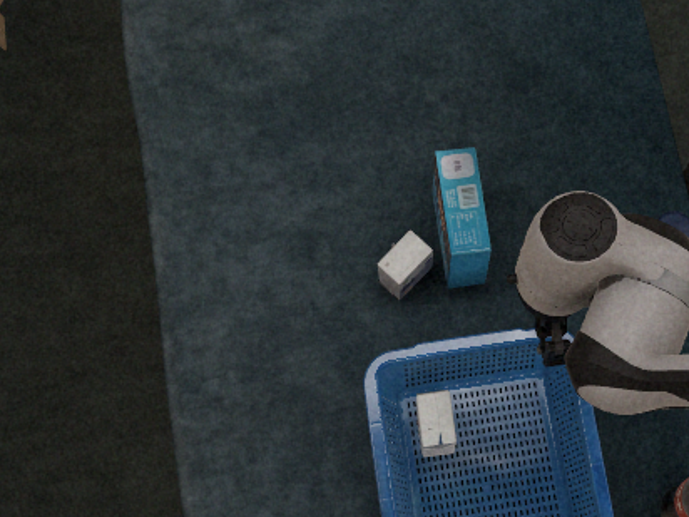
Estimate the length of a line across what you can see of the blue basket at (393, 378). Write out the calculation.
True span ≈ 27.1 cm
Edges: (371, 452), (595, 420)
Span in pixels = √((595 − 371)² + (452 − 420)²) = 226 px
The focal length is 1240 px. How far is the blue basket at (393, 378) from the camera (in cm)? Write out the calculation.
Distance = focal length × true span ÷ span in pixels = 1240 × 27.1 ÷ 226 = 148.7 cm
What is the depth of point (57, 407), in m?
2.276
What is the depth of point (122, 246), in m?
2.382
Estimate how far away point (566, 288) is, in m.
1.183
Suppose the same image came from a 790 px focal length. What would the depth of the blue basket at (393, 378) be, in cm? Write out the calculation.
Distance = focal length × true span ÷ span in pixels = 790 × 27.1 ÷ 226 = 94.7 cm
